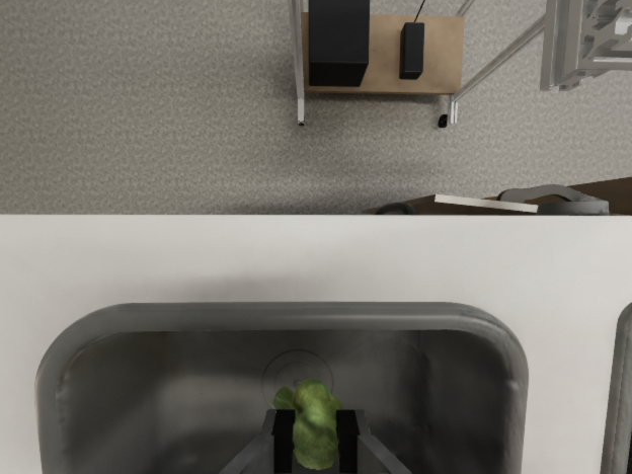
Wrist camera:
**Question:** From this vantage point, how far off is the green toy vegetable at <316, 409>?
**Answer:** 111 millimetres

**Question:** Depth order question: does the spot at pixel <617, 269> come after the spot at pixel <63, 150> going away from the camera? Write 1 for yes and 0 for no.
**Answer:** 0

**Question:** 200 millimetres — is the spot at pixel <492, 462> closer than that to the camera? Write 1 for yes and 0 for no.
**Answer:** 1

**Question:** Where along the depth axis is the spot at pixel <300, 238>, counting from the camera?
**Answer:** 105 millimetres

